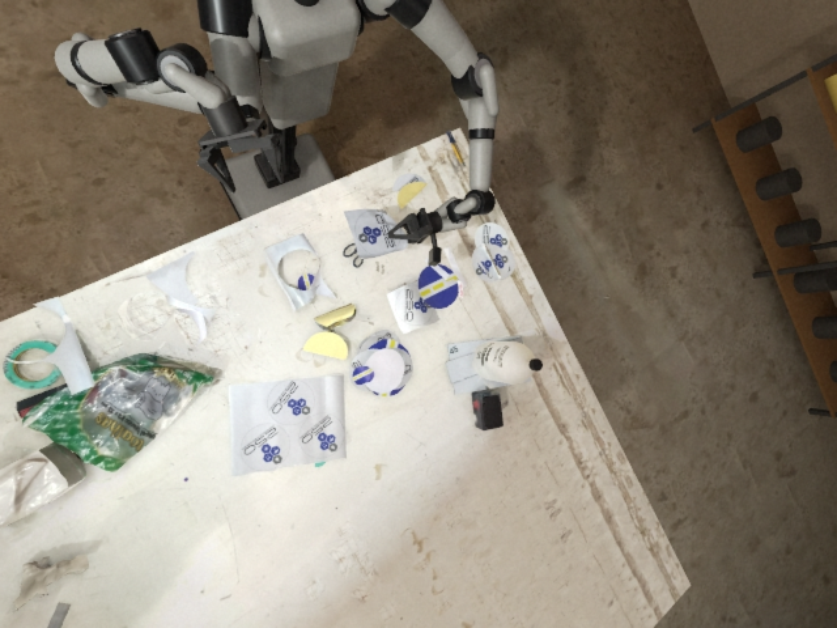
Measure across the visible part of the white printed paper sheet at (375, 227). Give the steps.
Actual span: about 12.3 cm
Endpoints: (369, 209), (385, 255)
Span in pixels = sqrt((385 - 369)^2 + (255 - 209)^2) = 49 px
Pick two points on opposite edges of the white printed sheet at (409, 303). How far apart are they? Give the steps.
Actual span: about 13.3 cm
Endpoints: (401, 286), (421, 326)
Span in pixels = sqrt((421 - 401)^2 + (326 - 286)^2) = 45 px
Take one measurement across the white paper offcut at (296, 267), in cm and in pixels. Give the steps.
Actual span: about 18.2 cm
Endpoints: (284, 239), (310, 300)
Span in pixels = sqrt((310 - 284)^2 + (300 - 239)^2) = 66 px
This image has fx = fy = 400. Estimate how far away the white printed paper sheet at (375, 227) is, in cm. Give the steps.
Depth = focal length * actual span / span in pixels = 400 * 12.3 / 49 = 100.4 cm
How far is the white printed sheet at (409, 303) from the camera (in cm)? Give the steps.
Depth = focal length * actual span / span in pixels = 400 * 13.3 / 45 = 118.2 cm
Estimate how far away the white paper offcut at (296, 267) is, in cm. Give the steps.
Depth = focal length * actual span / span in pixels = 400 * 18.2 / 66 = 110.3 cm
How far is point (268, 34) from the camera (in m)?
0.751
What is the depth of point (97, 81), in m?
0.682
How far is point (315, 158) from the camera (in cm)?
189.4
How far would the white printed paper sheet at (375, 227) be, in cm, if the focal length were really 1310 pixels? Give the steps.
Depth = focal length * actual span / span in pixels = 1310 * 12.3 / 49 = 328.8 cm
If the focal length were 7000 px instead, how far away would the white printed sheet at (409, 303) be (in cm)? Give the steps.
Depth = focal length * actual span / span in pixels = 7000 * 13.3 / 45 = 2068.9 cm
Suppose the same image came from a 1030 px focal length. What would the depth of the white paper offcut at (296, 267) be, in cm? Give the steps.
Depth = focal length * actual span / span in pixels = 1030 * 18.2 / 66 = 284.0 cm
